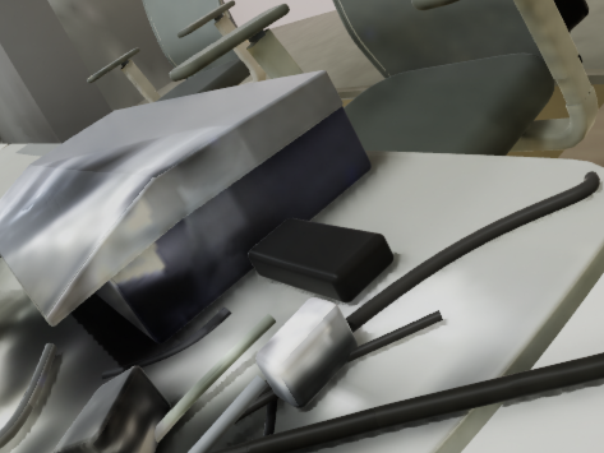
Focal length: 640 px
Is the dark boxy block located at (121,402) at less than 80mm from the camera? Reply YES or NO.
NO
Is the black rectangular block located at (307,253) at less than 100mm from the camera? Reply YES or NO.
NO
Is the grey slab located at (138,176) at less than 400mm from the camera? Reply YES or NO.
YES
Is the white plug located at (294,369) at less than 90mm from the camera? Reply YES or NO.
NO
Is point (363,162) at less than 130mm from the camera? Reply YES or NO.
NO
Is point (429,3) at less than 600mm from the camera? Reply YES or NO.
NO
What's the range from the camera to point (439,266) (millimetres)?
195
